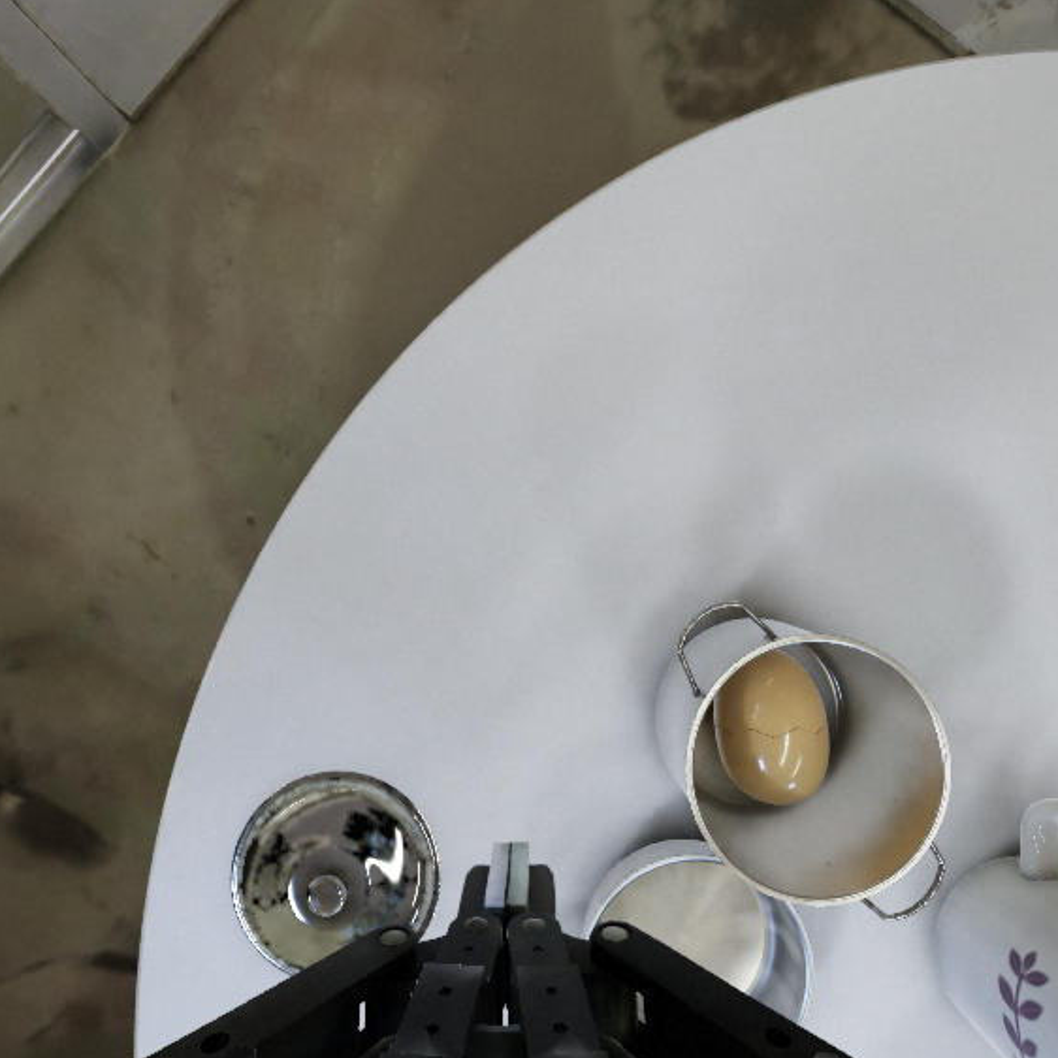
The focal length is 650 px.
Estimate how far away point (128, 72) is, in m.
0.996
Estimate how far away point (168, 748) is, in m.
1.013
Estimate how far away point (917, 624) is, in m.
0.302
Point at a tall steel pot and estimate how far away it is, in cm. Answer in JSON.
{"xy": [874, 765], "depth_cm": 27.1}
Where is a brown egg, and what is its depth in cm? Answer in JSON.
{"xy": [767, 778], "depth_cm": 25.4}
